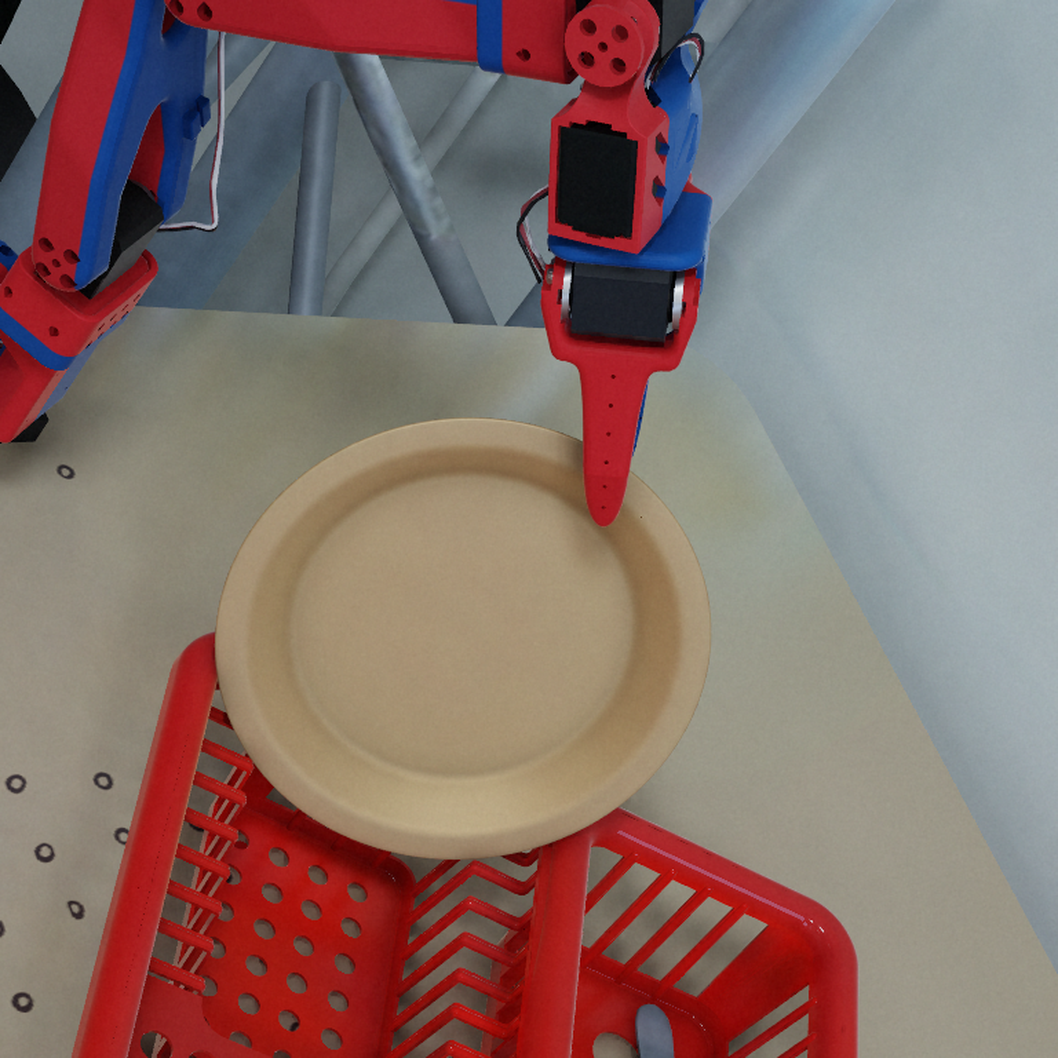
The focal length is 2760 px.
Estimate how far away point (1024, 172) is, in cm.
127.8
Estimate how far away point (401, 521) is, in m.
0.916
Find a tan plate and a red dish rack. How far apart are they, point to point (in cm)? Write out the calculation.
Tan plate: at (361, 646), depth ≈ 93.4 cm
Red dish rack: at (533, 993), depth ≈ 91.2 cm
Offset across the image ≈ 12.8 cm
Depth offset = 93.4 - 91.2 = 2.2 cm
Total distance = sqrt(offset across the image^2 + depth offset^2) = sqrt(12.8^2 + 2.2^2) = 13.0 cm
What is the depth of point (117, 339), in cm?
110.2
